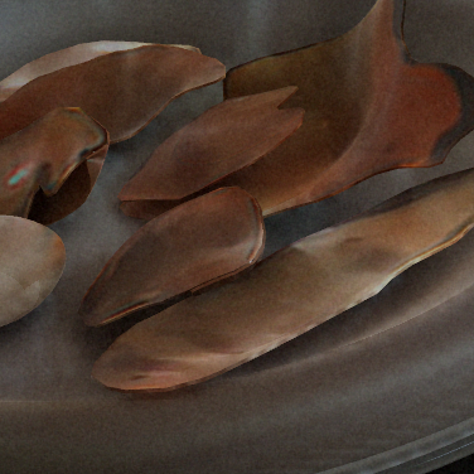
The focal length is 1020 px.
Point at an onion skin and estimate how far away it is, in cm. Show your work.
Location: (177, 246)
Opposite edges: (84, 294), (263, 218)
Apparent size = sqrt((263 - 84)^2 + (294 - 218)^2) = 194 px
Physical size: about 3.3 cm
Depth = focal length * physical size / apparent size = 1020 * 3.3 / 194 = 17.4 cm
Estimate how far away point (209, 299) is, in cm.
16.0
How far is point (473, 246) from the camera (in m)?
0.182
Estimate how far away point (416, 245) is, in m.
0.165
